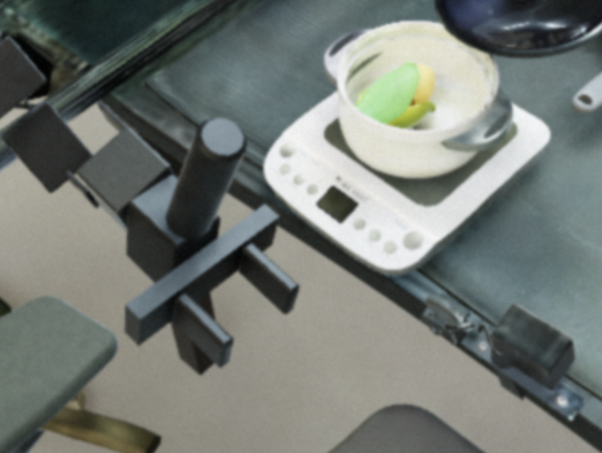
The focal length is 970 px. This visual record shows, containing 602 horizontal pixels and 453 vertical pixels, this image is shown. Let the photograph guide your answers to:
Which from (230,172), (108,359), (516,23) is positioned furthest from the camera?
(108,359)

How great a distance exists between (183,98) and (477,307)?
1.019 ft

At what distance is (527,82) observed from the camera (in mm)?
816

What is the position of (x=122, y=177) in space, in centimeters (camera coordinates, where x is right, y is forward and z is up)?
(-9.4, 50.5, 2.6)

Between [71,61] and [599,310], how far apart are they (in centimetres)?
48.9

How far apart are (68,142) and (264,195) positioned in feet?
0.80

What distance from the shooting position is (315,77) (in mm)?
830

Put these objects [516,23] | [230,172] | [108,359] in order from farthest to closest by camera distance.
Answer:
[108,359]
[516,23]
[230,172]

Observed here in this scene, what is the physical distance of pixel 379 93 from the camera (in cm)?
70.8

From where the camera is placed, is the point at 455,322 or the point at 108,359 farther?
the point at 108,359

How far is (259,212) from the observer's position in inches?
20.82

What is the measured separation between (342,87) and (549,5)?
0.505ft

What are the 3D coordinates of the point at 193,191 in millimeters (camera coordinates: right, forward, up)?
(-50, 451, 16)

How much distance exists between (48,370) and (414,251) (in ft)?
0.93

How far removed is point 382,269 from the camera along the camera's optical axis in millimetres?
689

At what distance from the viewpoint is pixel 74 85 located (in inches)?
31.92

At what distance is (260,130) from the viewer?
79.4cm

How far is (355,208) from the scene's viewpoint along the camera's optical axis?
705 mm

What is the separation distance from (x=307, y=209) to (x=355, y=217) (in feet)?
0.12

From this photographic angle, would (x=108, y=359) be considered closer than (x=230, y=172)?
No

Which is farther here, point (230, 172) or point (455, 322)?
point (455, 322)

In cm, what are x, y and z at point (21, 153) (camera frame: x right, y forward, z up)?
(-15.3, 52.7, 4.0)

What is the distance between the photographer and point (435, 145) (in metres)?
0.68
